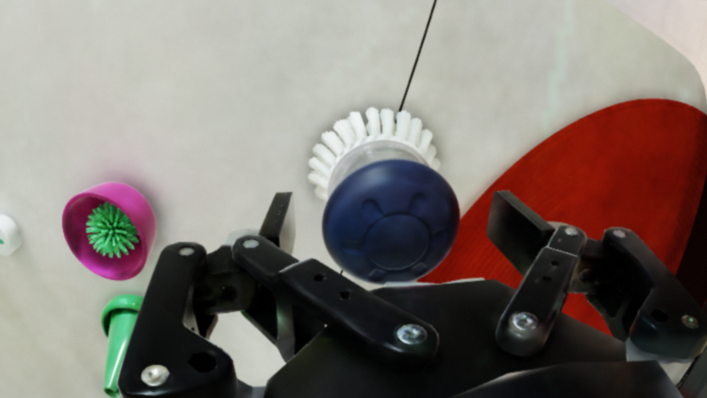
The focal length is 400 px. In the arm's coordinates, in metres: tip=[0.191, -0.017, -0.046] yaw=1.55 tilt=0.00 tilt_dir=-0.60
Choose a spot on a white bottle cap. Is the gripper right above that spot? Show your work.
White bottle cap: pixel (7, 240)
Spot straight below the gripper: (386, 186)
Offset right in the picture: about -0.273 m
Offset up in the picture: about -0.064 m
Picture right, in the arm's axes = (cos(yaw), sin(yaw)) = (cos(1.55), sin(1.55)) = (0.021, 1.000)
Picture up, in the arm's axes = (-sin(yaw), cos(yaw)) = (-1.000, 0.021)
Move = offset right * picture right + offset up * picture up = -0.273 * (0.021, 1.000) + (-0.064) * (-1.000, 0.021) = (0.058, -0.274) m
Goal = tip + move = (0.191, -0.017) + (0.058, -0.274) = (0.249, -0.291) m
Distance to move = sqrt(0.058^2 + (-0.274)^2) = 0.280 m
Lined up (within 0.02 m)? 0.280 >= 0.02, so no
